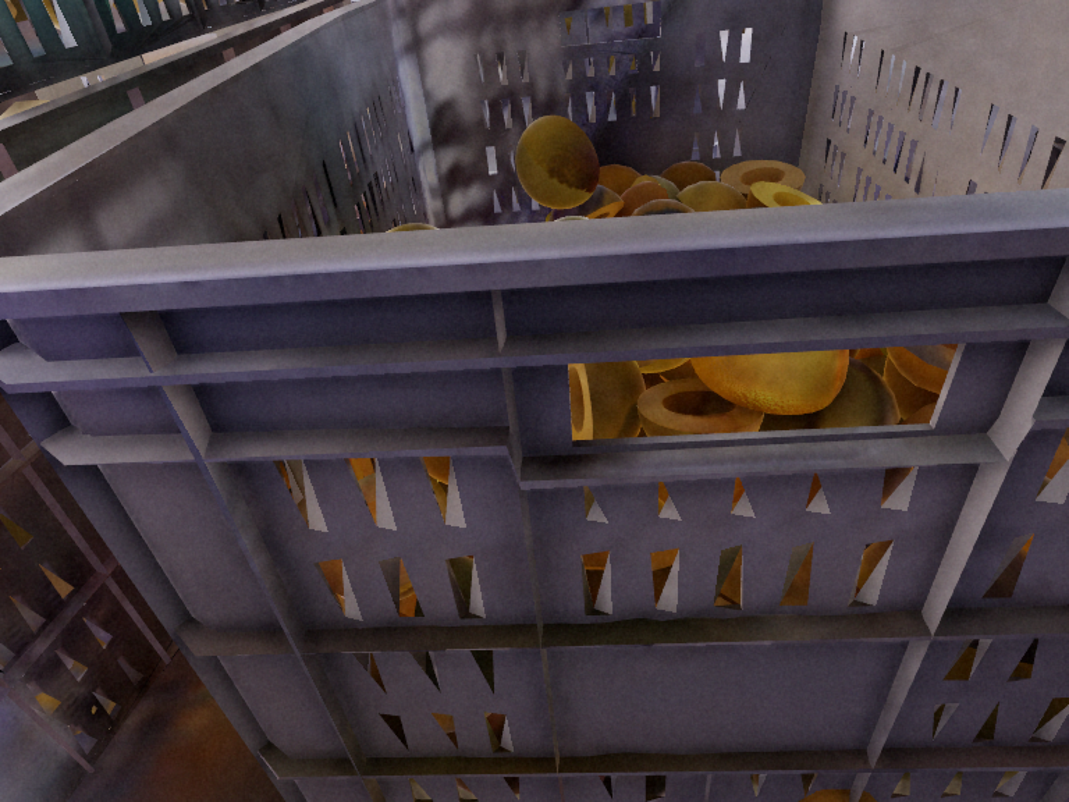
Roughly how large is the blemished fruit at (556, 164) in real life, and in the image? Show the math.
Real span ≈ 4.8 cm
Opposite edges: (534, 119), (577, 205)
Apparent span = √((577 - 534)² + (205 - 119)²) = 96 px
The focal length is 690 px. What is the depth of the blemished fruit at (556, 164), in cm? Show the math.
Distance = focal length · real span / apparent span = 690 · 4.8 / 96 = 34.5 cm
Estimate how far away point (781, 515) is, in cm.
16.5
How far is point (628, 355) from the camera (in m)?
0.126
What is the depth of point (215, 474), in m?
0.153
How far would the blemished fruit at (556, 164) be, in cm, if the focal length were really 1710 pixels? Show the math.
Distance = focal length · real span / apparent span = 1710 · 4.8 / 96 = 85.5 cm
